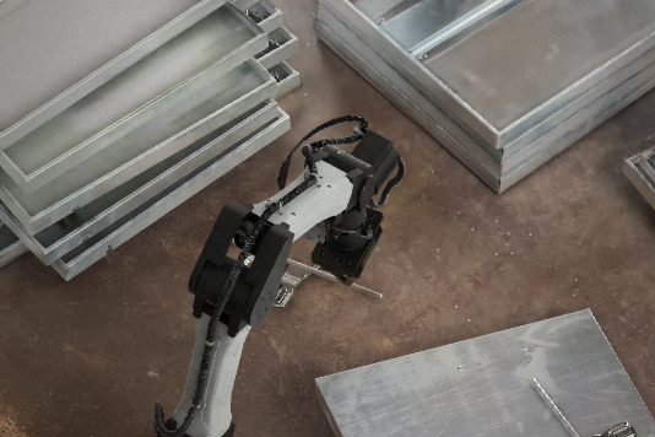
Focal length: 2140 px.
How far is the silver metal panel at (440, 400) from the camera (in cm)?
297.0
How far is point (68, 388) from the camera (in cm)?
294.0
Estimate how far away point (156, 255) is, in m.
3.08
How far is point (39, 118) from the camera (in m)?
2.92
